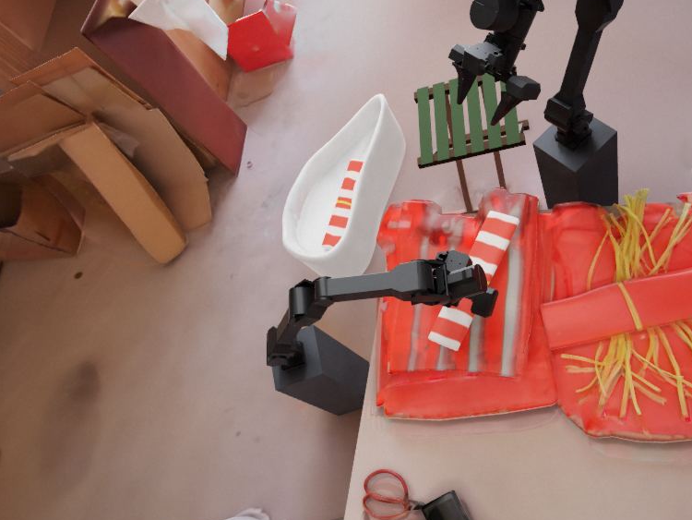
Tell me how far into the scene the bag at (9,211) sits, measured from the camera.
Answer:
2.5m from the camera.
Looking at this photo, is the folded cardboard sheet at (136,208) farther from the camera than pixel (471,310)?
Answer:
Yes.
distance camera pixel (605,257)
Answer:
1.3m, roughly.
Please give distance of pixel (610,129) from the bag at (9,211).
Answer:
That's roughly 2.2m.
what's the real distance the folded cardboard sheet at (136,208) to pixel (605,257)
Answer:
Close to 1.7m.
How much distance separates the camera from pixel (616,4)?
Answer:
Roughly 1.2m.
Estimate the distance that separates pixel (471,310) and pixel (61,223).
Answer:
About 2.0m, straight-line.
